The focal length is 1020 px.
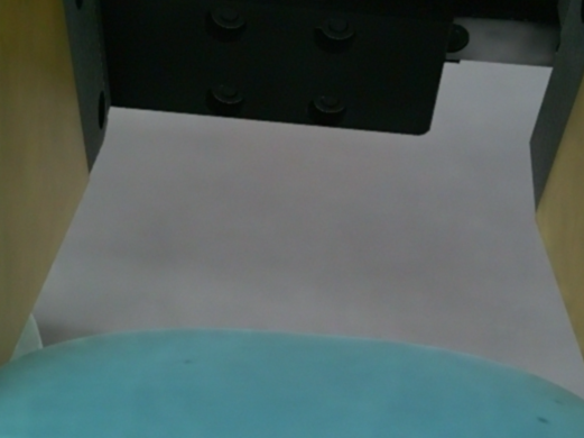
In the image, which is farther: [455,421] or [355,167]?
[355,167]

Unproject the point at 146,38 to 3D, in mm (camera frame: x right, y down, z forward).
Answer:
(-22, -27, 153)

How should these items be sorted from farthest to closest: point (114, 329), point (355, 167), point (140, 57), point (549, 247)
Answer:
point (355, 167) > point (114, 329) > point (140, 57) > point (549, 247)

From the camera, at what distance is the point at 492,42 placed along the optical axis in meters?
0.162

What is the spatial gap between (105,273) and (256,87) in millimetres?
153

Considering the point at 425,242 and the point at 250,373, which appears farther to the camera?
the point at 425,242

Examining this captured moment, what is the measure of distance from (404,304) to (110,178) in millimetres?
114

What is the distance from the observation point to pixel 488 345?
0.264 m

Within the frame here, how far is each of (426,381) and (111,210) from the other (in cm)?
24.1

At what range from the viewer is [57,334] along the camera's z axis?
11.03 inches

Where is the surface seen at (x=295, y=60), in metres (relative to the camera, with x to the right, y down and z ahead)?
(0.001, -0.024, 0.154)

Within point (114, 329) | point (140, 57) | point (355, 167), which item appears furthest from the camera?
point (355, 167)

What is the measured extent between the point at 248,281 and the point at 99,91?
144 mm

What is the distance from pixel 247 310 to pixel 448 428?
0.199 m

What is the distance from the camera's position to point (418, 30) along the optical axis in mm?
148

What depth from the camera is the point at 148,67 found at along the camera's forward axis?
0.157 metres

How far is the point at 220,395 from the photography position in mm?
87

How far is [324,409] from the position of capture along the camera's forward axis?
0.280 ft

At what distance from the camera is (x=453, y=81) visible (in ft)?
1.221

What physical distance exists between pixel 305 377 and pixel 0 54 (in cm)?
4.2

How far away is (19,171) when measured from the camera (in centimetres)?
10.8

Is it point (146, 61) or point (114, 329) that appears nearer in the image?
point (146, 61)

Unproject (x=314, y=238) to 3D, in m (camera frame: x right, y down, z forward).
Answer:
(0.007, 0.006, 0.305)
